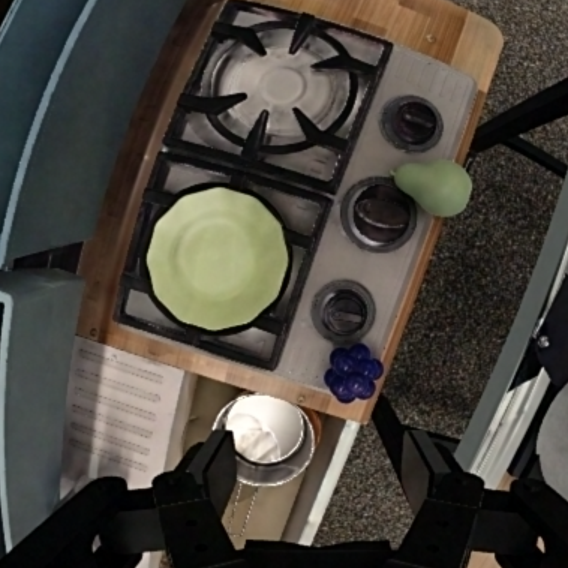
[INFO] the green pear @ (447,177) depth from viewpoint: 10in.
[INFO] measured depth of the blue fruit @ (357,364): 12in.
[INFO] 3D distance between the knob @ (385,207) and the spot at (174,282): 6in.
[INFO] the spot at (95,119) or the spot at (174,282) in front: The spot at (95,119).
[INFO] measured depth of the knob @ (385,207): 11in.
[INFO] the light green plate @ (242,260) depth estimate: 12in.
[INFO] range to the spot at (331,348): 13in.
